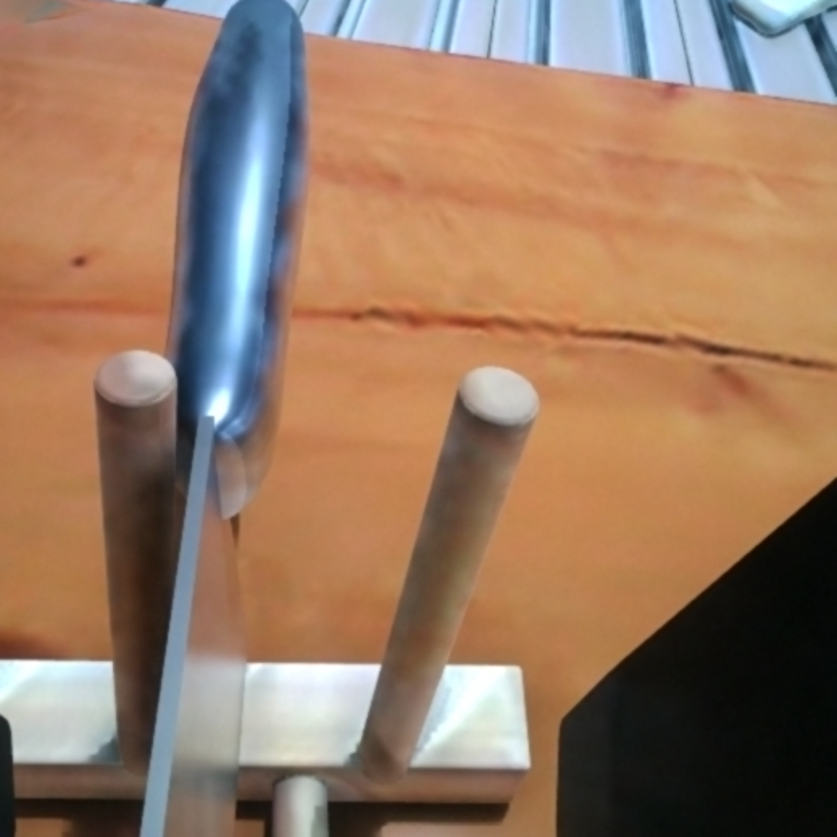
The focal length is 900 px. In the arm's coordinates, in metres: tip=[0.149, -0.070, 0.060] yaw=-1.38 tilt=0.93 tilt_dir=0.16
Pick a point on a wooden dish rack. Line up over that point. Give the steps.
Wooden dish rack: pixel (420, 700)
Spot straight below the gripper: below the image
Error right in the image ≈ 0.021 m
Error up in the image ≈ 0.031 m
Image right, in the arm's axes = (cos(yaw), sin(yaw)) = (cos(-1.38), sin(-1.38)) = (0.190, -0.982)
Image up, in the arm's axes = (-sin(yaw), cos(yaw)) = (0.982, 0.190)
Move = error right × image right + error up × image up = 0.021 × (0.190, -0.982) + 0.031 × (0.982, 0.190) = (0.034, -0.015) m
Goal = tip + move = (0.149, -0.070) + (0.034, -0.015) = (0.183, -0.085) m
Length of the move = √(0.034² + (-0.015)²) = 0.037 m
Lined up before moving (within 0.02 m)? 0.037 ≥ 0.02, so no
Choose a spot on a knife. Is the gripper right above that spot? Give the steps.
Knife: pixel (266, 128)
Spot straight below the gripper: below the image
Error right in the image ≈ -0.007 m
Error up in the image ≈ 0.101 m
Image right, in the arm's axes = (cos(yaw), sin(yaw)) = (cos(-1.38), sin(-1.38)) = (0.190, -0.982)
Image up, in the arm's axes = (-sin(yaw), cos(yaw)) = (0.982, 0.190)
Move = error right × image right + error up × image up = -0.007 × (0.190, -0.982) + 0.101 × (0.982, 0.190) = (0.098, 0.026) m
Goal = tip + move = (0.149, -0.070) + (0.098, 0.026) = (0.247, -0.044) m
Length of the move = √(0.098² + 0.026²) = 0.101 m
Lined up (within 0.02 m)? 0.101 ≥ 0.02, so no
